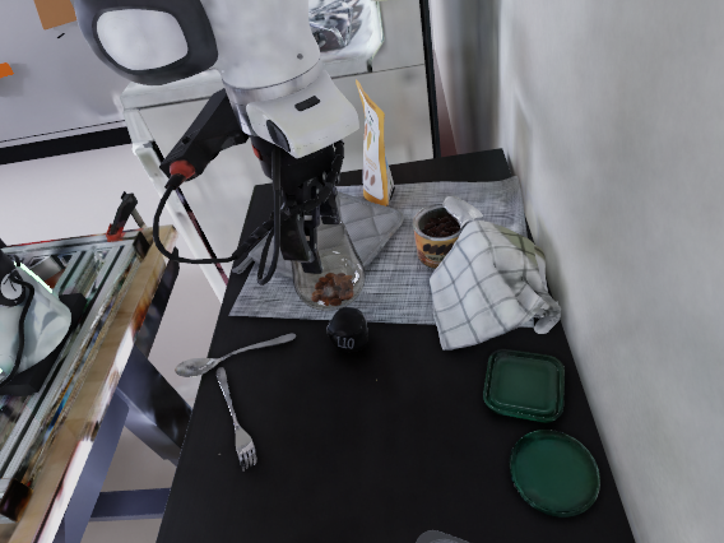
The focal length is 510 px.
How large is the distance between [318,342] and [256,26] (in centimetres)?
44.3

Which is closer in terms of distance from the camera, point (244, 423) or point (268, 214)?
point (244, 423)

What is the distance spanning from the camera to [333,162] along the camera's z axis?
493mm

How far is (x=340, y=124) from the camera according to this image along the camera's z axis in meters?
0.413

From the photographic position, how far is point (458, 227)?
782 millimetres

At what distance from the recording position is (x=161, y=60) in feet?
1.291

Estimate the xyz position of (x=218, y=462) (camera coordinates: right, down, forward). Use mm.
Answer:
(-175, 233, 616)

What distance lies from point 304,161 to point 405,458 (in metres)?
0.349

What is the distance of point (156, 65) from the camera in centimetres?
39.7

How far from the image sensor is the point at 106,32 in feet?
1.260

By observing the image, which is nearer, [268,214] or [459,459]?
[459,459]

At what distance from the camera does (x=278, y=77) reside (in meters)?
0.410

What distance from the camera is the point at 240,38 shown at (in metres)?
0.388

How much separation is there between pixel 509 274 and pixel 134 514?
44.28 inches

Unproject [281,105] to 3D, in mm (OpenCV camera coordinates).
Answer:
(-66, -137, 419)

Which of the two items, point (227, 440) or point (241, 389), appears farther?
point (241, 389)

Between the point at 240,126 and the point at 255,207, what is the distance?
53.3 centimetres
